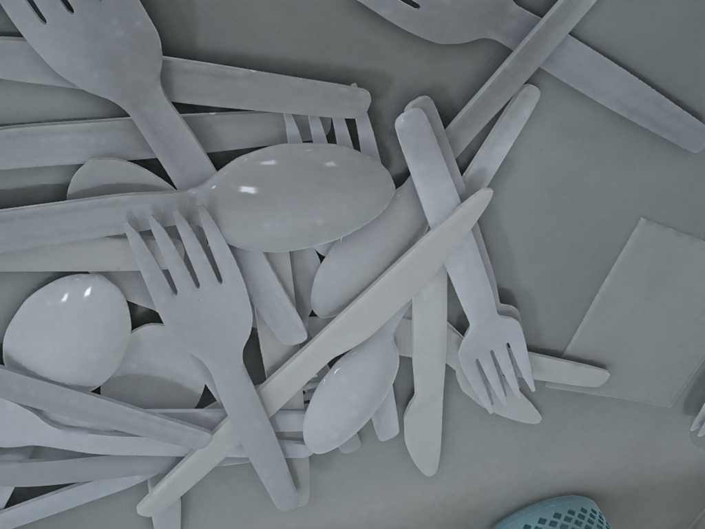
lens-to-white plastic knife located at (x=399, y=279) distance - 0.241 m
camera range to the point at (x=67, y=70) - 0.174 m
the point at (x=217, y=495) vs the white plastic spoon located at (x=96, y=326) depth delta - 0.102 m
the white fork located at (x=92, y=39) camera distance - 0.167 m
depth to the point at (x=274, y=60) - 0.197 m
the point at (x=218, y=109) vs the point at (x=346, y=333) farther - the point at (x=346, y=333)
